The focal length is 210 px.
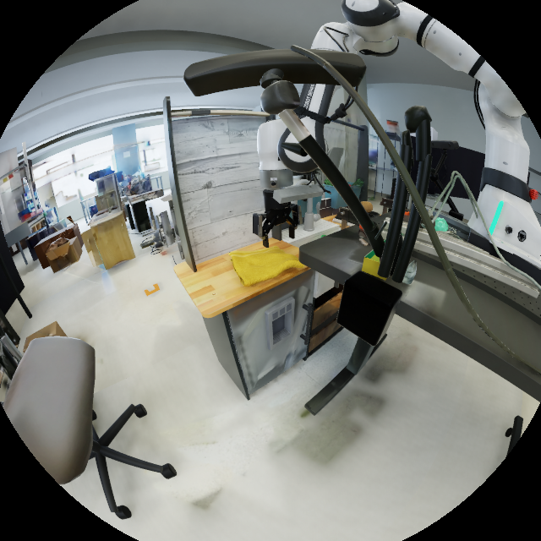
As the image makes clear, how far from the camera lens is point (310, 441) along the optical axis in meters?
0.606

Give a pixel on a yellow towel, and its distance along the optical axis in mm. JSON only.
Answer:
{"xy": [251, 272], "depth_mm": 558}

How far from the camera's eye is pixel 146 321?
3.960 feet

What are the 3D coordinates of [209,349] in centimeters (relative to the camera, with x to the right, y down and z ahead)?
(-33.2, 42.8, 103.5)

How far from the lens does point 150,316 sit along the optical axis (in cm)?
125.1

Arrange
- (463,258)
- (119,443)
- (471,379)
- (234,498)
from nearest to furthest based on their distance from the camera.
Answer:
(463,258) < (234,498) < (119,443) < (471,379)

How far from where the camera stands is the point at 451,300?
22.0cm

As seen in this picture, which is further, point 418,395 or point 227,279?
point 418,395

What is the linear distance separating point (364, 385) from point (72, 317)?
7.205 ft

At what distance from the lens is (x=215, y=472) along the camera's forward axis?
19.46 inches

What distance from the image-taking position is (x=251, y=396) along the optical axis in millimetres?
801

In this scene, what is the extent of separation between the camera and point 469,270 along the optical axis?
0.259 meters

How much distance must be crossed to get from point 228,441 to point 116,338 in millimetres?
987

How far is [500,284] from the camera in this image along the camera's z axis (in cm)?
21.4

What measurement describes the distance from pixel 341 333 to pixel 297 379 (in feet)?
1.273

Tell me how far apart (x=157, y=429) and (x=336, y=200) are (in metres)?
1.376

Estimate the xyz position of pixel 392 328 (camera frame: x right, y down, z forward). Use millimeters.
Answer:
(742, 352, 1077)

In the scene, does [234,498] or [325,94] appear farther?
[234,498]
